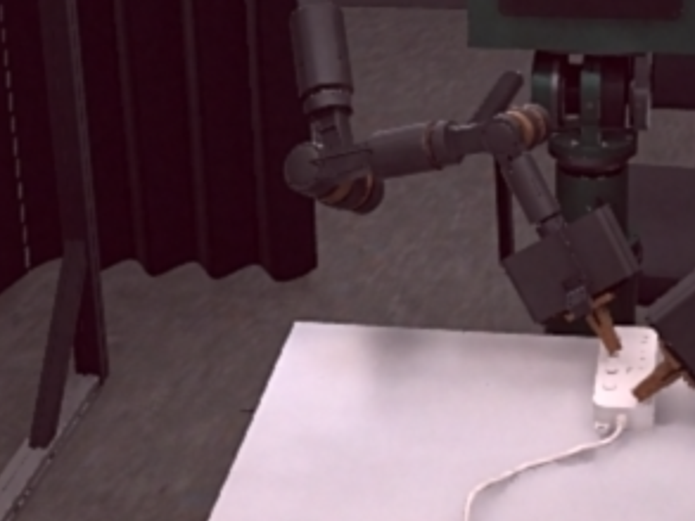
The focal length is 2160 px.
Which sits further from the lens, the point at (314, 252) or the point at (397, 474)?
Answer: The point at (314, 252).
In this image, which is closer: the point at (662, 67) or the point at (228, 39)?
Answer: The point at (662, 67).
What's the as-the-crow-flies distance from the point at (143, 413) to the point at (228, 39) in cm? No need to be exact. Spell it out.
Answer: Seventy-nine centimetres.
The point at (361, 166) or the point at (162, 330), farther from camera?
Answer: The point at (162, 330).
Depth estimate for the point at (143, 413), please. In cm, please. No need to be exact. Spell it out.
Answer: Four hundred two centimetres.
If I drew a straight line from the point at (397, 474) to the point at (361, 166), how long would it be in cm? No need to be exact. Spell it out.
Answer: Forty-seven centimetres.
